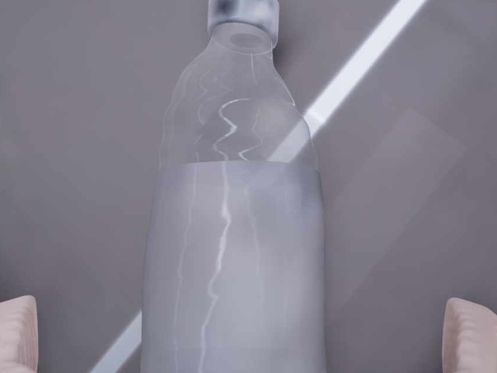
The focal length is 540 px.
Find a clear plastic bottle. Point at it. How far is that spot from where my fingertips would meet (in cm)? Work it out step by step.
Where the fingertips would meet: at (241, 310), depth ≈ 17.7 cm
Clear plastic bottle: at (232, 116), depth ≈ 18.1 cm
Ahead = object depth − fingertip depth = 18.1 − 17.7 = 0.4 cm
Right of the fingertips ≈ -0.3 cm
Down from the fingertips ≈ -6.4 cm
Straight-line distance = √(ahead² + right² + down²) = √(0.4² + (-0.3)² + (-6.4)²) = 6.4 cm
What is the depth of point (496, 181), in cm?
22.3
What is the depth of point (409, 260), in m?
0.221
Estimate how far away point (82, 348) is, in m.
0.232
